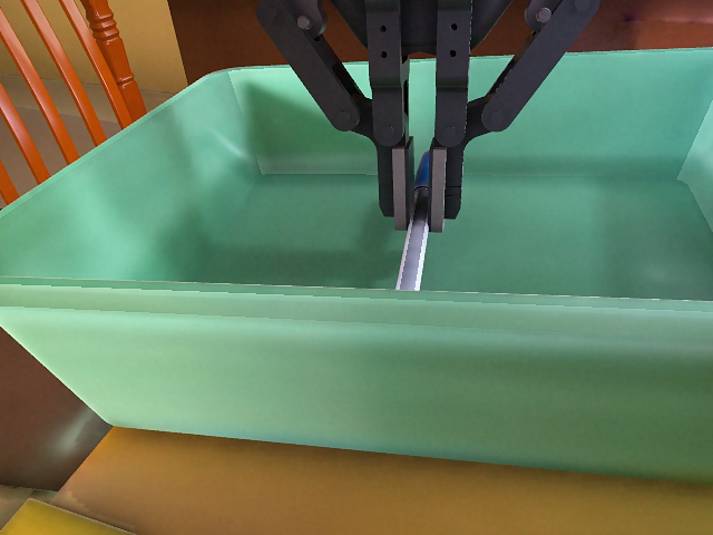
- Distance, pixel (653, 312) to pixel (203, 134)? Give it in meters. Leave out the unit.
= 0.259
- Give the depth of pixel (142, 230) relative to the camera. Give it in meters. Leave out the unit.
= 0.263
- I'm wondering how far pixel (179, 203) is from pixel (459, 73). Give it in meters. Leave out the unit.
= 0.145
